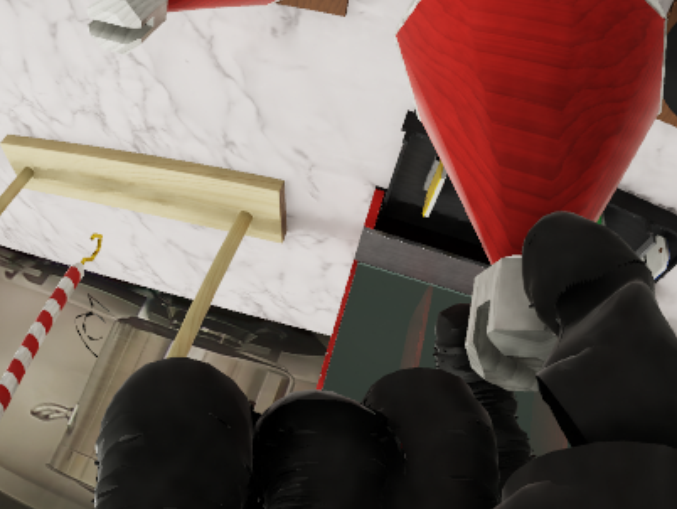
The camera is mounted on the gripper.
Say which is nearer to the lens: the hat at (497, 88) or the spot at (484, 412).
Answer:
the spot at (484, 412)
Say which is nearer to the lens: the wooden rack at (187, 184) or the candy cane at (7, 381).
Answer:
the candy cane
Say which is nearer to the lens: the spot at (202, 218) or the spot at (576, 118).
Answer:
the spot at (576, 118)
